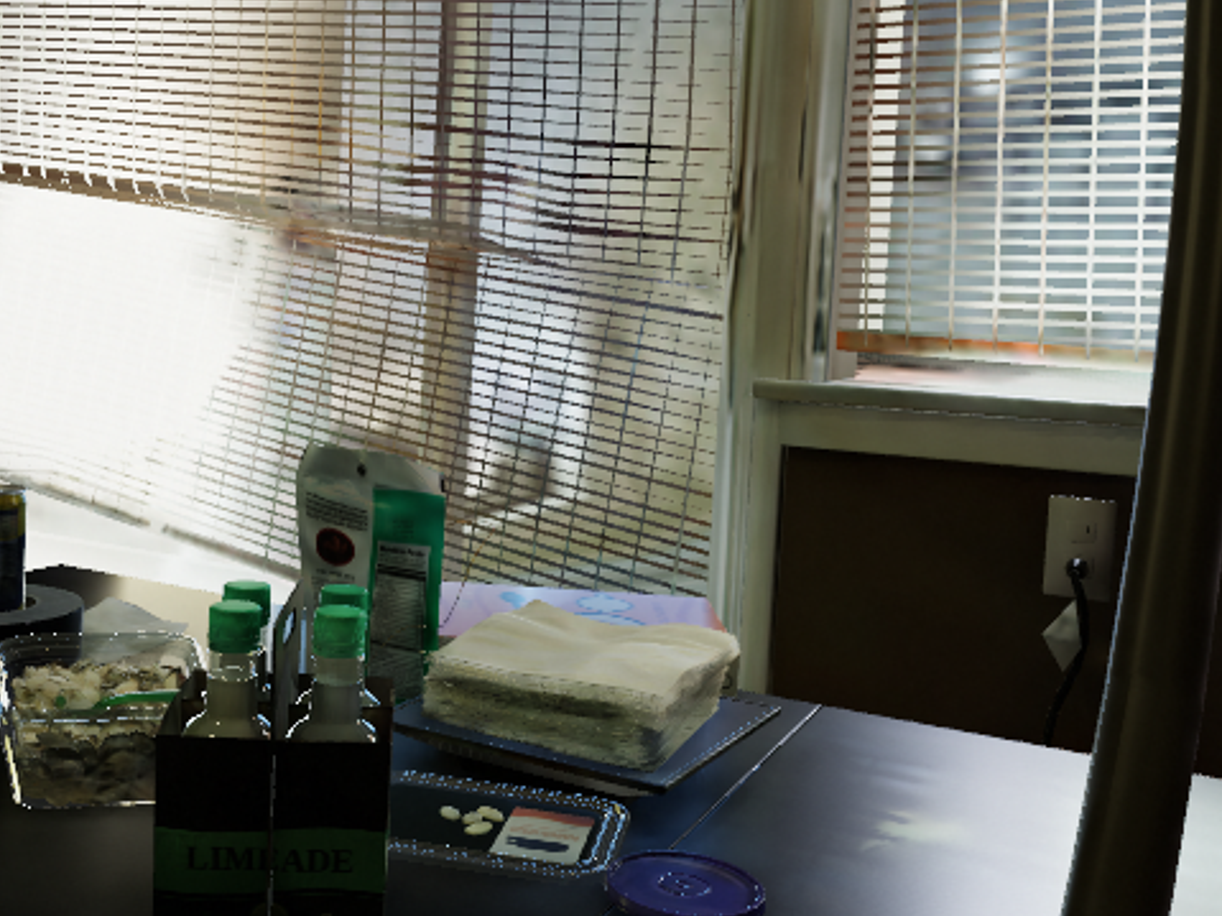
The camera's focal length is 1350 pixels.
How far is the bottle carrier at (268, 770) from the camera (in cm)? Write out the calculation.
Physical span: about 11.0 cm
Edge pixels: (155, 766), (390, 775)
Span in pixels = sqrt((390 - 155)^2 + (775 - 766)^2) = 235 px
Depth = focal length * physical span / span in pixels = 1350 * 11.0 / 235 = 63.2 cm
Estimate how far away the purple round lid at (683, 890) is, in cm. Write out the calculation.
Physical span: about 8.8 cm
Edge pixels: (604, 890), (765, 890)
Span in pixels = 765 - 604 = 161 px
Depth = focal length * physical span / span in pixels = 1350 * 8.8 / 161 = 73.8 cm
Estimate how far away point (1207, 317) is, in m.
0.063
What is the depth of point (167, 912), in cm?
63.9
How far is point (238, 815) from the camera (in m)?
0.636
